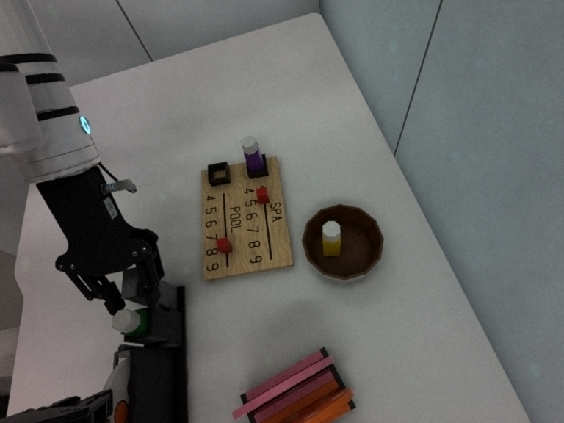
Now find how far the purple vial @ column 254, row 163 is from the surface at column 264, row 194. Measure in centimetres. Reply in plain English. The purple vial @ column 254, row 163 lies at a distance from the surface at column 264, row 194 of about 5.2 centimeters.
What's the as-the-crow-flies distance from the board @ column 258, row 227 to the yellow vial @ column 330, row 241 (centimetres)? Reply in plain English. The actual distance between the board @ column 258, row 227 and the yellow vial @ column 330, row 241 is close to 11.4 centimeters.
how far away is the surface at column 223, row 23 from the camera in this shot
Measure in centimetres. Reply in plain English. Looking through the camera, the surface at column 223, row 23 is about 61.1 centimeters away.
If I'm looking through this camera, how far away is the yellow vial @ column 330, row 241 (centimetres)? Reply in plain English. The image puts the yellow vial @ column 330, row 241 at a depth of 35.1 centimeters.
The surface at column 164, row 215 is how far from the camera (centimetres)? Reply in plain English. The scene depth at the surface at column 164, row 215 is 46.4 centimeters.
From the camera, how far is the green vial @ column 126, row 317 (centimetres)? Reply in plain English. The z-distance from the camera to the green vial @ column 126, row 317 is 29.2 centimeters.
